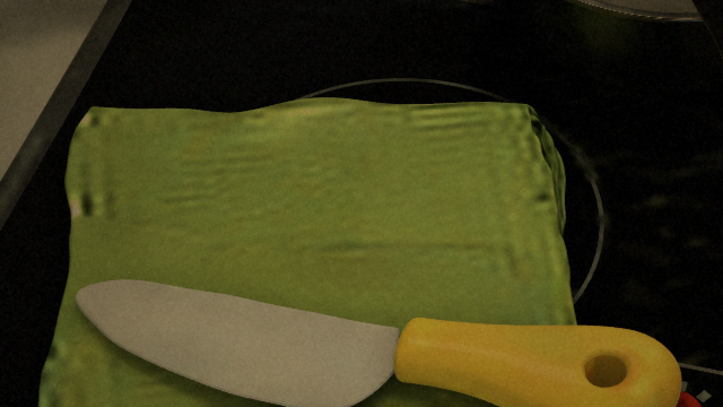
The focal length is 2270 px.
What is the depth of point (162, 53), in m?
0.55
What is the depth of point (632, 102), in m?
0.53
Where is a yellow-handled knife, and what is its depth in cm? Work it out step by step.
Position in the image: (253, 343)
Edges: (102, 332), (681, 389)
Size in pixels = sqrt((681 - 102)^2 + (389 - 332)^2) = 582 px
Real size ≈ 12.0 cm
Depth = focal length * real size / size in pixels = 2270 * 12.0 / 582 = 46.8 cm
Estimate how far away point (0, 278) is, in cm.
49.8
